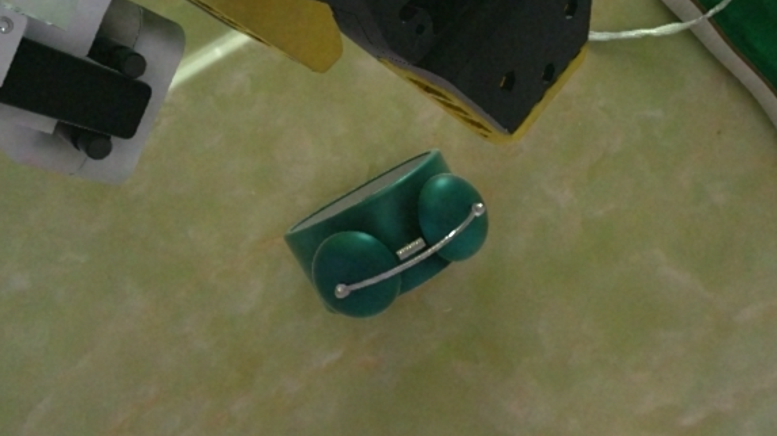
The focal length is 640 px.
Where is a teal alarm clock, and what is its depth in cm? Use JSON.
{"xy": [415, 218], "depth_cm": 28.1}
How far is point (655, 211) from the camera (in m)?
0.383
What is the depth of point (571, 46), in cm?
16.7
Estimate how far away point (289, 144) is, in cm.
37.0
